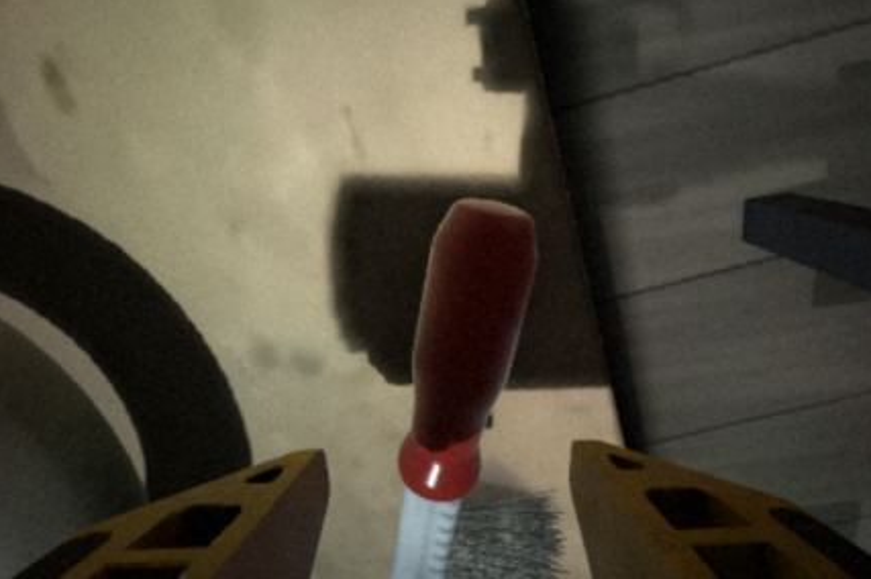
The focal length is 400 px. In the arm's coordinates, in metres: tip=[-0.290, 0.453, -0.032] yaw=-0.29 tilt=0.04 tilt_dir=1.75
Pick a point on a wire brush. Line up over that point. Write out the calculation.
Wire brush: pixel (451, 380)
Spot straight below the gripper: (450, 391)
Error right in the picture: about 0.001 m
Error up in the picture: about 0.003 m
Picture right, in the arm's axes = (cos(yaw), sin(yaw)) = (cos(-0.29), sin(-0.29)) = (0.958, -0.286)
Picture up, in the arm's axes = (-sin(yaw), cos(yaw)) = (0.286, 0.958)
Move = error right * picture right + error up * picture up = 0.001 * (0.958, -0.286) + 0.003 * (0.286, 0.958) = (0.002, 0.003) m
Target = tip + move = (-0.290, 0.453) + (0.002, 0.003) = (-0.288, 0.456) m
Distance to move = sqrt(0.002^2 + 0.003^2) = 0.004 m
Lined up already (within 0.02 m)? 0.004 < 0.02, so yes
